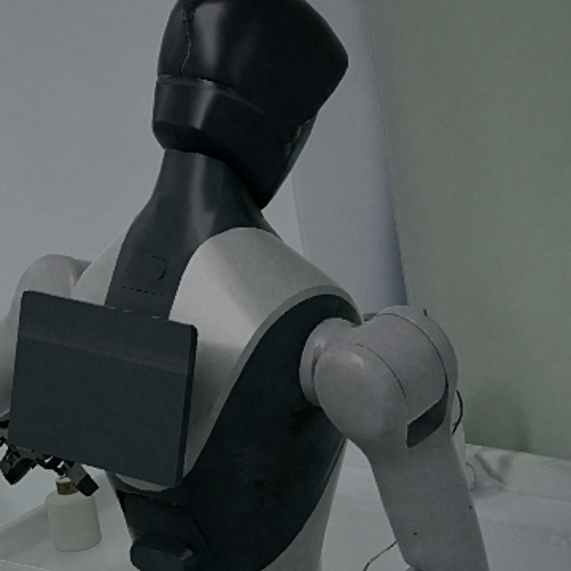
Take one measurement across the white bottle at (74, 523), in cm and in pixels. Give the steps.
True size ≈ 7.8 cm
Edges: (69, 494), (79, 551)
Size in pixels = √((79 - 69)² + (551 - 494)²) = 58 px
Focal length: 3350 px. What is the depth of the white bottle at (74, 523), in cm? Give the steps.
Depth = focal length · true size / size in pixels = 3350 · 7.8 / 58 = 450.5 cm
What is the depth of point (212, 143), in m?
3.56
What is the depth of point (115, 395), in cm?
356.0
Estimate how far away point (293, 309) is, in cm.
353.4
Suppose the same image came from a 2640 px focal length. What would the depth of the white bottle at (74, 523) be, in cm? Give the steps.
Depth = focal length · true size / size in pixels = 2640 · 7.8 / 58 = 355.0 cm
